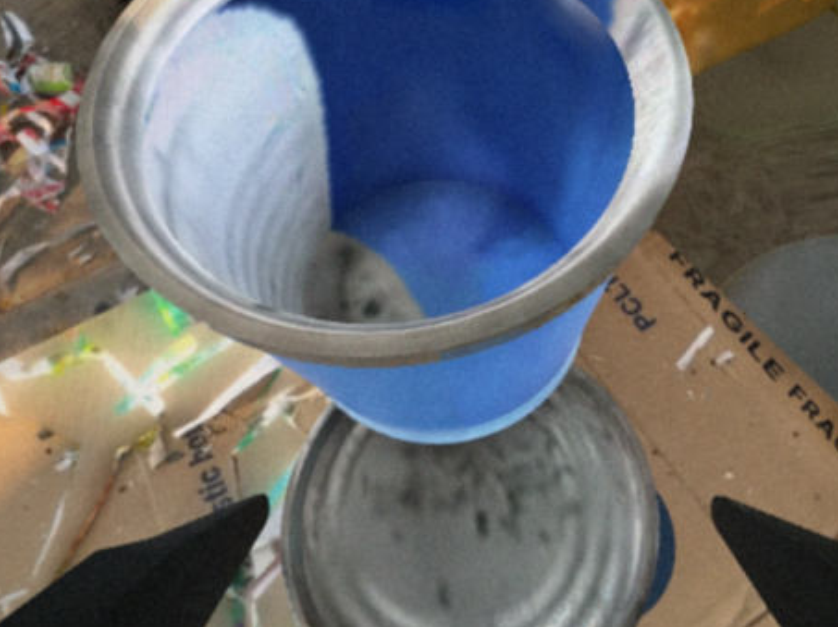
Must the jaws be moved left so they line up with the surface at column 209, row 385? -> Yes
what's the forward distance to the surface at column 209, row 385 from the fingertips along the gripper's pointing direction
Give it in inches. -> 7.8 in
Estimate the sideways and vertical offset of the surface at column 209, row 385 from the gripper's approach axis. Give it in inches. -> Left by 7.4 in and down by 1.0 in
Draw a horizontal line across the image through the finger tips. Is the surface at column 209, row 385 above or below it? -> Above
